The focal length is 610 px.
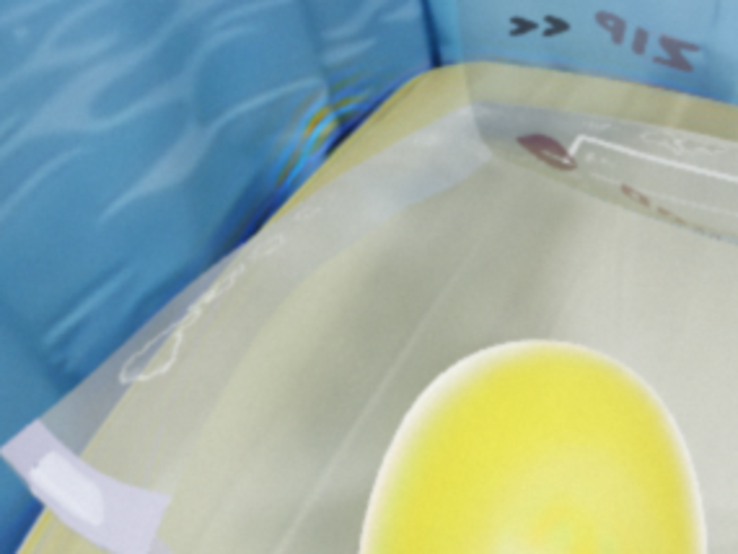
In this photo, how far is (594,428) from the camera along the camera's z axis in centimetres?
8.9

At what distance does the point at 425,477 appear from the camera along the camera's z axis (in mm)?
94

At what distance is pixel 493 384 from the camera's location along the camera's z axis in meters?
0.101

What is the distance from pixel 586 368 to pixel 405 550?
0.044 metres

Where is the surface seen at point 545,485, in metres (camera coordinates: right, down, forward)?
(0.025, 0.031, 0.084)

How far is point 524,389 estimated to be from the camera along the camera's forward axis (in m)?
0.097

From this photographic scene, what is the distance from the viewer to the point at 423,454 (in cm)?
9.8

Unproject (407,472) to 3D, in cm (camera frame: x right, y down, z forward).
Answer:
(0.6, 3.3, 9.9)

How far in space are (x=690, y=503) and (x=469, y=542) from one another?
0.130 feet

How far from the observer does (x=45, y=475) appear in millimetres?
98

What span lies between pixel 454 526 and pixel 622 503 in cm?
2.6

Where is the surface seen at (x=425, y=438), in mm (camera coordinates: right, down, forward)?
(9, 27, 100)

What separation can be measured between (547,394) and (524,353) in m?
0.013

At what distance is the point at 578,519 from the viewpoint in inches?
3.14

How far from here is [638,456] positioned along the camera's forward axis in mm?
87

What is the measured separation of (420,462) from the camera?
0.320 ft

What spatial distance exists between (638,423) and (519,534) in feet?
0.096
